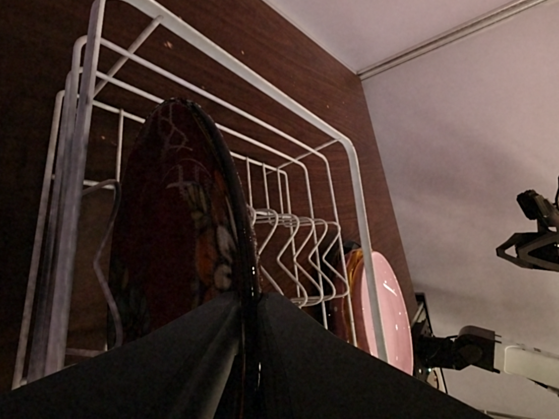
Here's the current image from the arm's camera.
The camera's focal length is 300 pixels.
After going 0.1 m forward, am I still short of the white wire dish rack seen at 56,255?
Answer: no
What lateral offset separates the white wire dish rack seen at 56,255 from the gripper's fingertips, in m?
Answer: 0.087 m left to line up with the white wire dish rack seen at 56,255.
